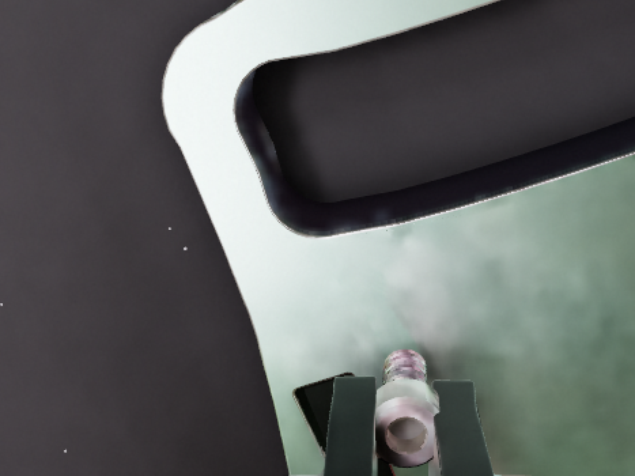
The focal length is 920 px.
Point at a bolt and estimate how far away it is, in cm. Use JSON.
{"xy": [401, 412], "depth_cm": 14.4}
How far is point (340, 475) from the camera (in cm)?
12.7
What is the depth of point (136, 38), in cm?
17.4
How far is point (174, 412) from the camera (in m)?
0.201
